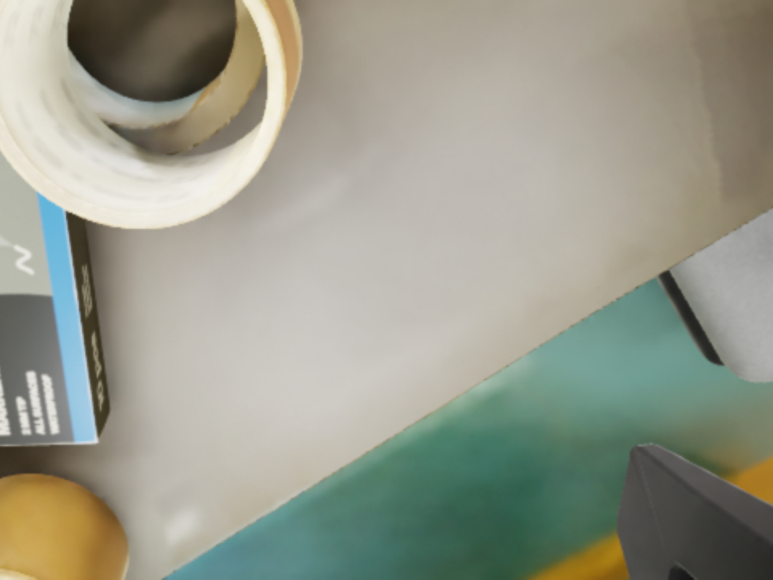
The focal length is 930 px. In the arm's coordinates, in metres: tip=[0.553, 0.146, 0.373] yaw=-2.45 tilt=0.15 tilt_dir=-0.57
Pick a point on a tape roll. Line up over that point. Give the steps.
Tape roll: at (60, 120)
Going straight down, the gripper lands at: (292, 97)
Gap right in the image ≈ -0.073 m
Gap up in the image ≈ 0.010 m (measured in the arm's xy plane; from this camera angle, the point appears below the landing spot)
Image right, in the arm's axes = (cos(yaw), sin(yaw)) = (cos(-2.45), sin(-2.45)) = (-0.770, -0.638)
Image up, in the arm's axes = (-sin(yaw), cos(yaw)) = (0.638, -0.770)
Move = gap right × image right + gap up × image up = -0.073 × (-0.770, -0.638) + 0.010 × (0.638, -0.770) = (0.063, 0.039) m
New position = tip + move = (0.553, 0.146) + (0.063, 0.039) = (0.616, 0.185) m
Distance to move = √(0.063² + 0.039²) = 0.074 m
Lined up before moving (within 0.02 m)? 0.074 ≥ 0.02, so no
